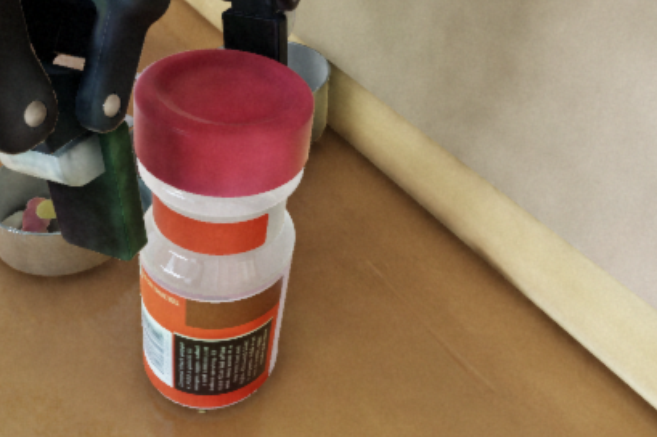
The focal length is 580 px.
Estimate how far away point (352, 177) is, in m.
0.359
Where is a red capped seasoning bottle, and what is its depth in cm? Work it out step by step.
Pixel: (198, 294)
Edge pixels: (139, 283), (285, 290)
Apparent size = √((285 − 139)² + (290 − 283)²) = 146 px
Real size ≈ 4.9 cm
Depth = focal length × real size / apparent size = 580 × 4.9 / 146 = 19.5 cm
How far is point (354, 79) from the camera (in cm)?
36.3
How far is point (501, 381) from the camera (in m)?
0.259
